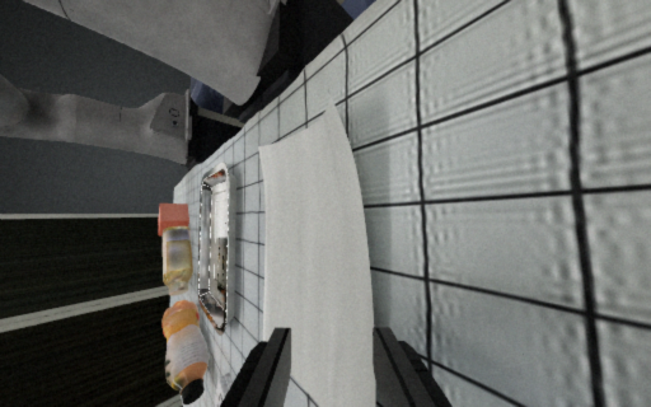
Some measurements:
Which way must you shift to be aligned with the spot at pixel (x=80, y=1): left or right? left
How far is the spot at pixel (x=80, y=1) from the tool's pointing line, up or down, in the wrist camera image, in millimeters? 217 up
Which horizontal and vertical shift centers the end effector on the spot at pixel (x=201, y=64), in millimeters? 130 left / 211 up
